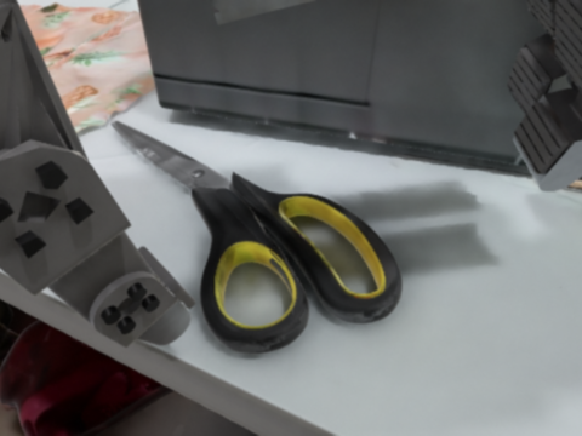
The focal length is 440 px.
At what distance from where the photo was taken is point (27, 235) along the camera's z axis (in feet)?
0.215

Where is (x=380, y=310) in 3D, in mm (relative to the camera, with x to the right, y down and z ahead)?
(33, 34, 162)

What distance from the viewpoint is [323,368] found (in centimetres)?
15.6

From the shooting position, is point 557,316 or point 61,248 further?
point 557,316

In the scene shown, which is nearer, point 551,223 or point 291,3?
point 291,3

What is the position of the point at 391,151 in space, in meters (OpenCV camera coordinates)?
(0.057, -0.038, 0.255)

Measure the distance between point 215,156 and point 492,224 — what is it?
15.5cm

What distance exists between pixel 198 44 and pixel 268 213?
0.388ft

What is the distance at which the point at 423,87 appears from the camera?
22.0 centimetres

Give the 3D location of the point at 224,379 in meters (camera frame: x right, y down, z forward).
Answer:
(-0.024, 0.058, 0.155)

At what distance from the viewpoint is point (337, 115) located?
0.809 ft

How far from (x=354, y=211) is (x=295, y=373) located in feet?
0.298

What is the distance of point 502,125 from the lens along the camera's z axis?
21.7 cm

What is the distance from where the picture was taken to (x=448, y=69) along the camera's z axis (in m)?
0.211

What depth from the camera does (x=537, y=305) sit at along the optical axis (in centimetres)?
17.1

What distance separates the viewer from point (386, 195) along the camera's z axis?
0.226 metres

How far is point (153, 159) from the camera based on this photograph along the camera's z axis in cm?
25.1

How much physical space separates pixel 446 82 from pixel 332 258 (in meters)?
0.103

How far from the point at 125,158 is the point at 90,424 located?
75.6 centimetres

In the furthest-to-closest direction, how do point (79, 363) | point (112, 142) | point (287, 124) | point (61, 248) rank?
point (79, 363), point (112, 142), point (287, 124), point (61, 248)

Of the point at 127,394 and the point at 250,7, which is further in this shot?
the point at 127,394

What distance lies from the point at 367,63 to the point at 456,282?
0.116 metres

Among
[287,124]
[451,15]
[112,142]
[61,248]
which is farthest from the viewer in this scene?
[112,142]
